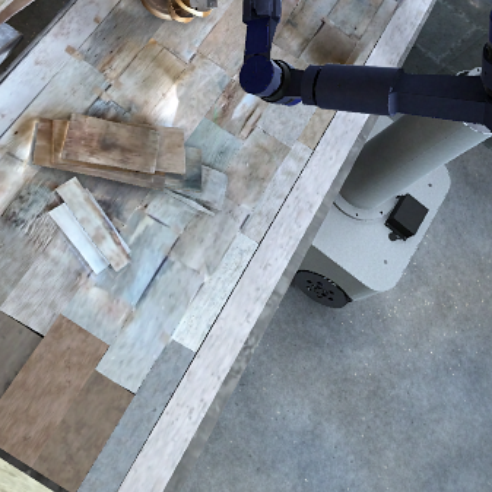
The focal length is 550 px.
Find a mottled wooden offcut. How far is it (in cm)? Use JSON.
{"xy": [76, 191], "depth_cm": 104.0}
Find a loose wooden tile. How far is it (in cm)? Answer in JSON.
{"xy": [165, 155], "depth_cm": 108.8}
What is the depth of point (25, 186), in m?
1.024
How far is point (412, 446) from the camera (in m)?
1.861
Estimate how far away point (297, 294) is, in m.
1.910
